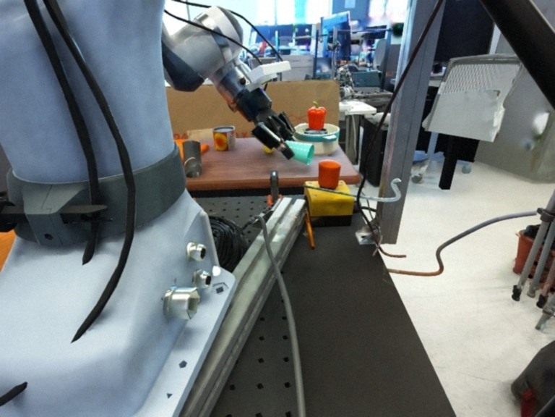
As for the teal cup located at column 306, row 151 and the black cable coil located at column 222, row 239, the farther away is the teal cup.
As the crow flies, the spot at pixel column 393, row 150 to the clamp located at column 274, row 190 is 9.5 inches.
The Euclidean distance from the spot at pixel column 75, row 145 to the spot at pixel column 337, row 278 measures 13.3 inches.
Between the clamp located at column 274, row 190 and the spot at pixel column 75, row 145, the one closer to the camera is the spot at pixel column 75, row 145.
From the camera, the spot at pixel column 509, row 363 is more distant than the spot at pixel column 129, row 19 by 35.7 inches.
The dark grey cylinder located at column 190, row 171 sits 28.2 inches from the camera.
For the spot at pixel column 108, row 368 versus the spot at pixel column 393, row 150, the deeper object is the spot at pixel column 393, row 150.
